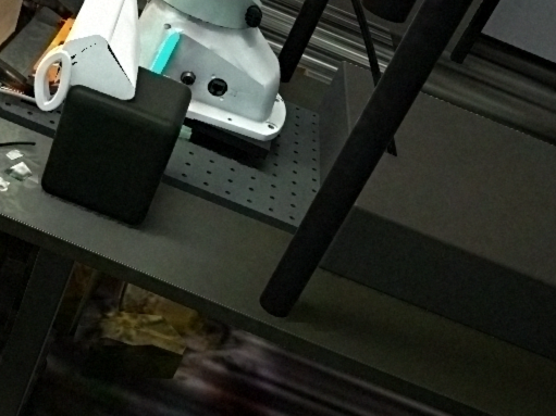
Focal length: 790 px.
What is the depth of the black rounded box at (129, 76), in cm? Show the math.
Real size ≈ 14.4 cm
Endpoints: (55, 47), (190, 101)
Apparent size = sqrt((190 - 55)^2 + (101 - 47)^2) = 145 px
Depth = focal length * real size / apparent size = 790 * 14.4 / 145 = 78.5 cm
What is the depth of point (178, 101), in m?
0.753
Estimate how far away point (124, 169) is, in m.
0.738
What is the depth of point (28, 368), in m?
1.161
